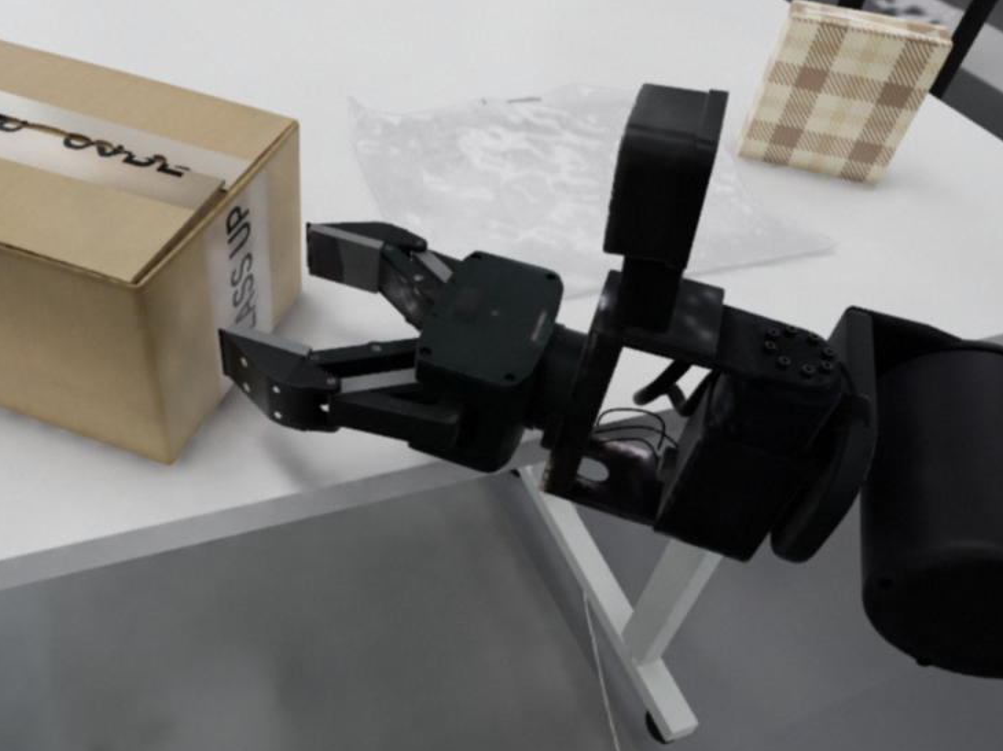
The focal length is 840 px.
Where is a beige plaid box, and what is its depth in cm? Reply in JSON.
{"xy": [833, 62], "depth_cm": 55.0}
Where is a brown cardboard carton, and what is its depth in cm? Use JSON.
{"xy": [116, 210], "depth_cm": 33.3}
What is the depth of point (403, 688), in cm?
114.6
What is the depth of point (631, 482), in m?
0.379
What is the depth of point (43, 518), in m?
0.354
